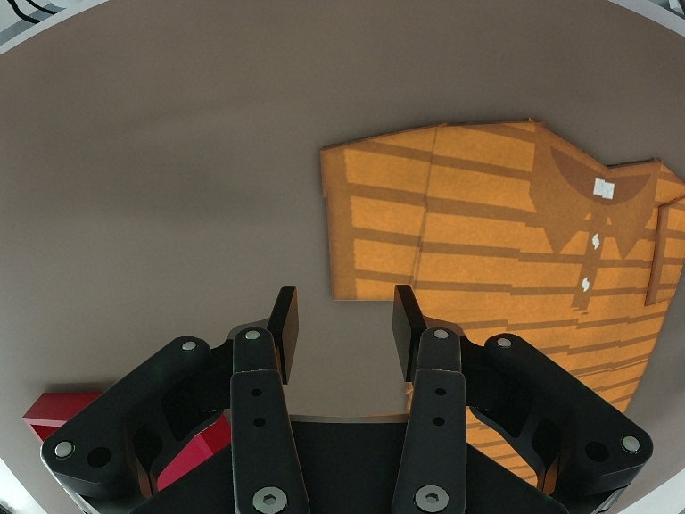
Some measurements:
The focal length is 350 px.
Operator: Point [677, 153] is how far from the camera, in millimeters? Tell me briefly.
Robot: 204 mm from the camera.
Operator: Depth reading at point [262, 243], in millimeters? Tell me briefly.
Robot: Maybe 216 mm.
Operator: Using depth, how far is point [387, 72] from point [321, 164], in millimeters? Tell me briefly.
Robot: ~68 mm
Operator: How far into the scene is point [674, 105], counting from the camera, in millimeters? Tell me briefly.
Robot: That's 190 mm.
